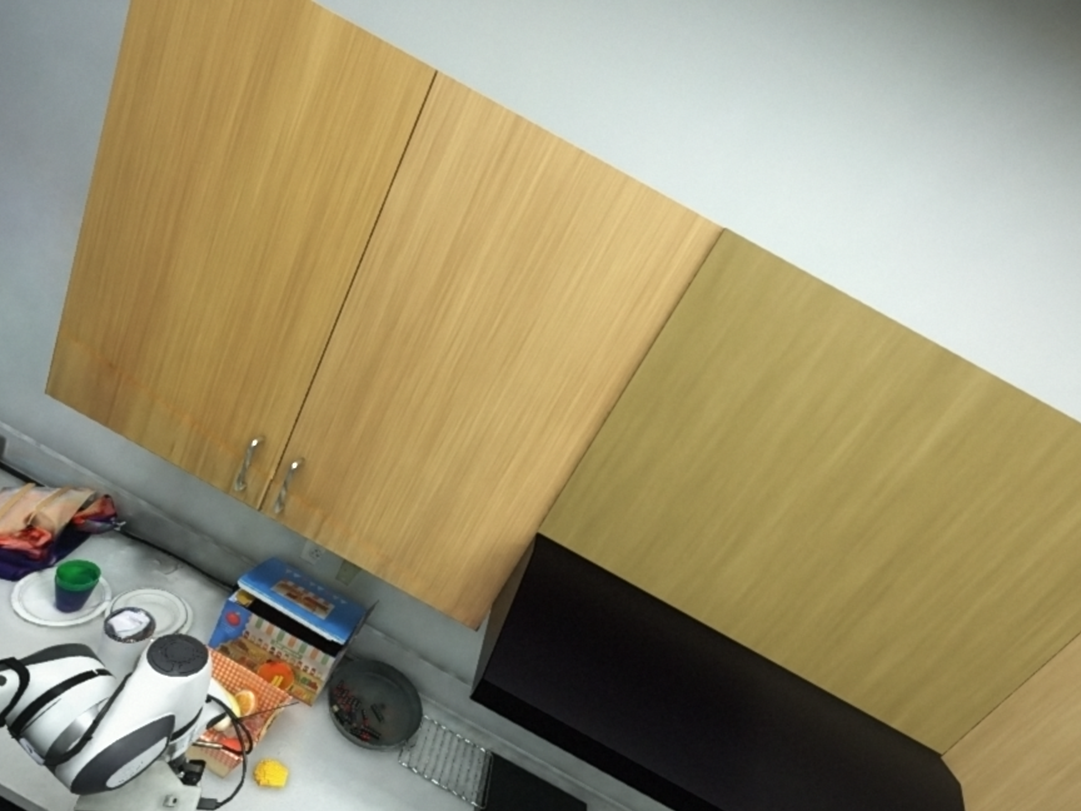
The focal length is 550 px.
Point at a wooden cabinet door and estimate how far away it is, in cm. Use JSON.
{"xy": [307, 122], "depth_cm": 80.6}
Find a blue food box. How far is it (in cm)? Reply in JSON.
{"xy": [309, 617], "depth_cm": 123.9}
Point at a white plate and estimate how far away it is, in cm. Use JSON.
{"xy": [40, 602], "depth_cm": 120.3}
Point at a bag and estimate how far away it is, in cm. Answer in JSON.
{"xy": [14, 517], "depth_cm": 129.3}
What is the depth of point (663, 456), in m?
0.854
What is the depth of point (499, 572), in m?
0.970
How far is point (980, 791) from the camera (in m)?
0.932
